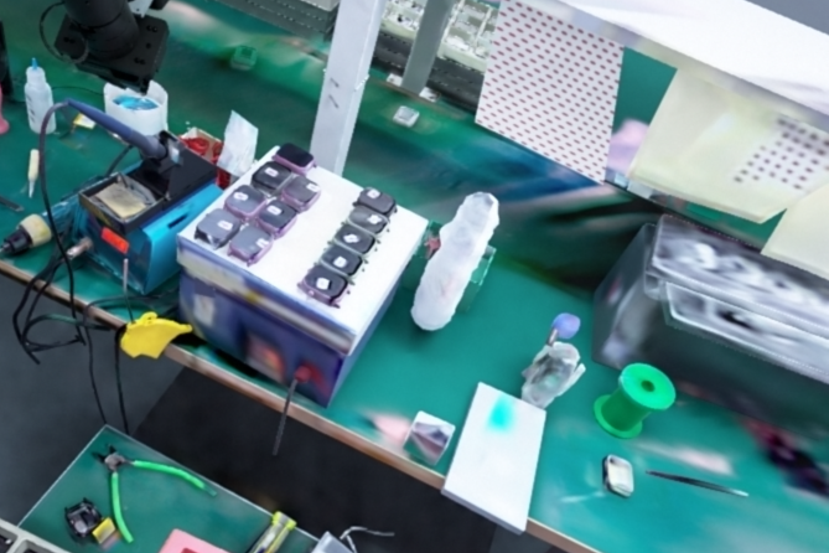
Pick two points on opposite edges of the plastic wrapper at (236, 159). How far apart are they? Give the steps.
Actual span ~ 9.5 cm
Opposite edges: (230, 184), (246, 120)
Span in pixels = sqrt((246 - 230)**2 + (184 - 120)**2) = 66 px
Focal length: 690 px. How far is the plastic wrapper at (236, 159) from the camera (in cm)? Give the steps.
Depth = focal length * actual span / span in pixels = 690 * 9.5 / 66 = 99.3 cm
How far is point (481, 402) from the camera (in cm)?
86.6
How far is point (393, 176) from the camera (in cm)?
113.3
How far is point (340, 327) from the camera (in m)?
0.718
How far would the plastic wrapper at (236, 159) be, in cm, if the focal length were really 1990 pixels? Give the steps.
Depth = focal length * actual span / span in pixels = 1990 * 9.5 / 66 = 286.4 cm
